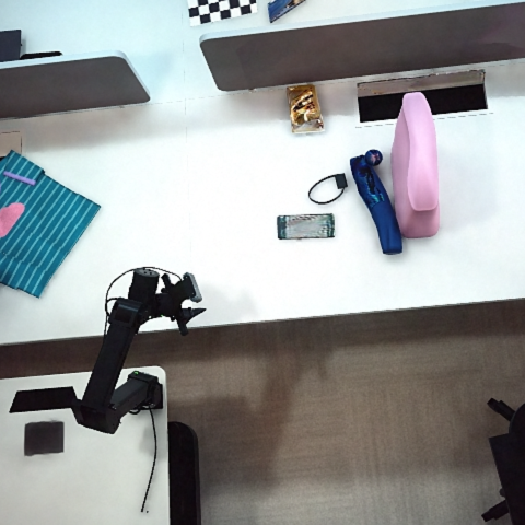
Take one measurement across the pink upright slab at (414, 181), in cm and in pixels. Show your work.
Real size ~ 39.6 cm
Endpoints: (410, 93), (418, 238)
Apparent size = sqrt((418 - 410)**2 + (238 - 93)**2) = 145 px
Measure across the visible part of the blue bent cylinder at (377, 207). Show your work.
Real size ~ 28.9 cm
Endpoints: (365, 155), (388, 254)
Apparent size = sqrt((388 - 365)**2 + (254 - 155)**2) = 102 px
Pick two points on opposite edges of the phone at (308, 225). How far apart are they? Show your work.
Real size ~ 16.5 cm
Endpoints: (276, 227), (334, 225)
Apparent size = sqrt((334 - 276)**2 + (227 - 225)**2) = 58 px
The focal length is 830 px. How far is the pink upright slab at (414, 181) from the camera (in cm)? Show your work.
Depth = focal length * real size / apparent size = 830 * 39.6 / 145 = 226.7 cm
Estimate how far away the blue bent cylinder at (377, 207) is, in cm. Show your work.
Depth = focal length * real size / apparent size = 830 * 28.9 / 102 = 235.2 cm
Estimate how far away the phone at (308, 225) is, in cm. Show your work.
Depth = focal length * real size / apparent size = 830 * 16.5 / 58 = 236.1 cm
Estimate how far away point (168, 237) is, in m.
2.411
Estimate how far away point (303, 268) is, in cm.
234.9
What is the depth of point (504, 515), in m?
2.827
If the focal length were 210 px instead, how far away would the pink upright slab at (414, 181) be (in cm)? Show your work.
Depth = focal length * real size / apparent size = 210 * 39.6 / 145 = 57.4 cm
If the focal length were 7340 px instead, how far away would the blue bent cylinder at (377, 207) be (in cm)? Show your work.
Depth = focal length * real size / apparent size = 7340 * 28.9 / 102 = 2079.7 cm
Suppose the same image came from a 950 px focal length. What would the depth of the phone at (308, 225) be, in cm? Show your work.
Depth = focal length * real size / apparent size = 950 * 16.5 / 58 = 270.3 cm
